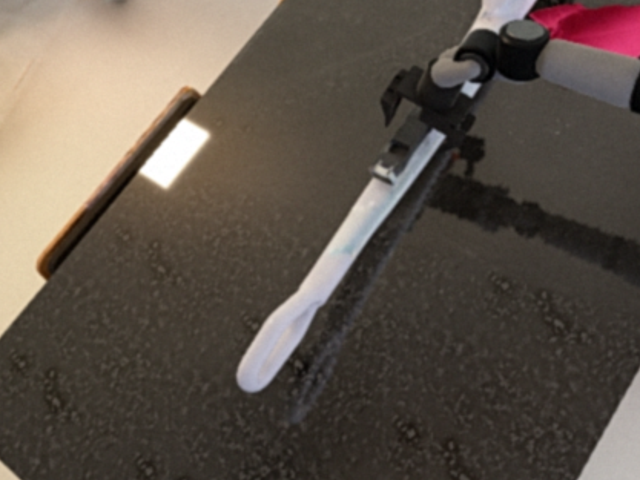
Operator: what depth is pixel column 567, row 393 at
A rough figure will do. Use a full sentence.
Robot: By my estimate, pixel column 567, row 393 is 1.1 metres from the camera.
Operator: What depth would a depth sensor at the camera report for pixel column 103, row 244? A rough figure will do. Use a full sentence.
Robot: From the lens, pixel column 103, row 244 is about 1.4 metres away.
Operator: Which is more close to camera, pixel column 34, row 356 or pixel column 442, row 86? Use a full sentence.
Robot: For pixel column 34, row 356 versus pixel column 442, row 86, closer to the camera is pixel column 442, row 86.
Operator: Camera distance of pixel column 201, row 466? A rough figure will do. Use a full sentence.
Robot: The depth of pixel column 201, row 466 is 1.2 metres.
